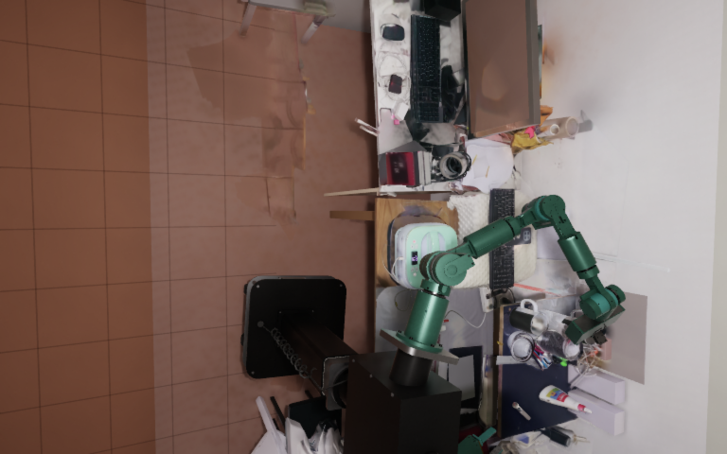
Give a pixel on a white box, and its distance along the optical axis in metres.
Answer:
(615,395), 1.465 metres

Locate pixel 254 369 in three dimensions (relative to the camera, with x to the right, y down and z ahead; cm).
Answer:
(-50.5, 65.8, 180.5)

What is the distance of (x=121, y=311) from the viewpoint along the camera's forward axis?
189.8 centimetres

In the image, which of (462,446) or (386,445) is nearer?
(386,445)

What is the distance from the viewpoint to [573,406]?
57.59 inches

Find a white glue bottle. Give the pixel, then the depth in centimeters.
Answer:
(549, 394), 154.5 centimeters

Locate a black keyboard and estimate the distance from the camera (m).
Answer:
(499, 272), 1.696 m

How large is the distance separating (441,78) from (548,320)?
1.071 meters

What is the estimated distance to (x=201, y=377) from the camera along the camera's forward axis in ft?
6.771

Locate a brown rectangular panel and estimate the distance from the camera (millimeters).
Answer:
[507, 38], 1338 millimeters

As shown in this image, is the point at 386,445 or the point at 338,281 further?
the point at 338,281

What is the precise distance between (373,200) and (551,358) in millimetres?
1368

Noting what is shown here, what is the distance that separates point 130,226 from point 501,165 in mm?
1778

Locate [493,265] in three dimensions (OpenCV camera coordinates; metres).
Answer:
(0.562, 0.166, 1.688)

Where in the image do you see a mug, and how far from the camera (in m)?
[521, 323], 1.438 m

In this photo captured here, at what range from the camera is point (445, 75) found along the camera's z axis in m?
1.691

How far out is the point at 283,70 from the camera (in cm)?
217.9

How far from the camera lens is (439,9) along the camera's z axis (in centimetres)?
161.1

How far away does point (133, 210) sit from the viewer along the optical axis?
6.242 feet

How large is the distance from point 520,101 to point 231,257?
1.581 m

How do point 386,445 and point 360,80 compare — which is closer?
point 386,445

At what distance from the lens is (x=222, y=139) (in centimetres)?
206.0
